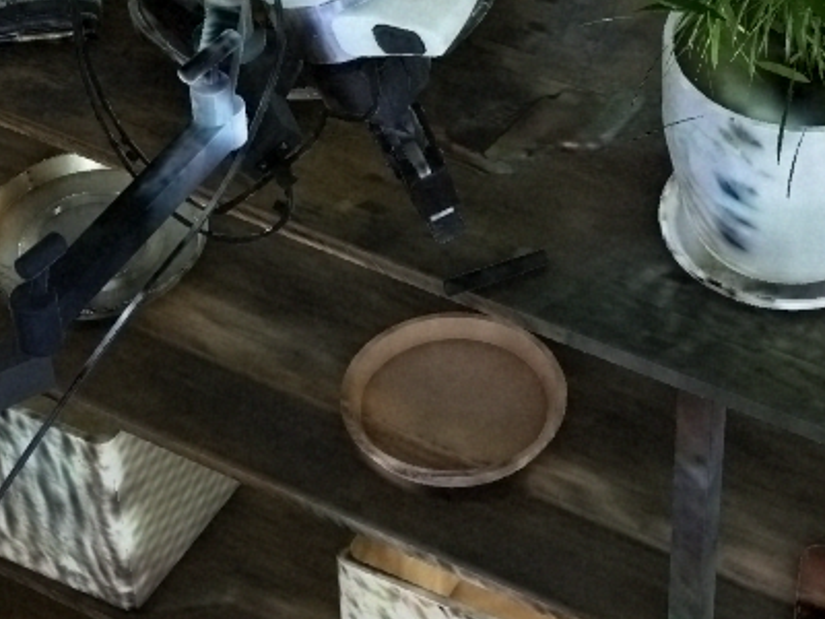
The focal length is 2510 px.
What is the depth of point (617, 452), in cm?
197.3
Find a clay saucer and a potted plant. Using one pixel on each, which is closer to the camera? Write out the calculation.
Clay saucer: pixel (427, 419), depth ≈ 199.9 cm
Potted plant: pixel (813, 91), depth ≈ 152.8 cm
Comparison: 152.8 < 199.9
Closer: potted plant
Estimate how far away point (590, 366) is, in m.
2.041
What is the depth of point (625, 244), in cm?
166.5
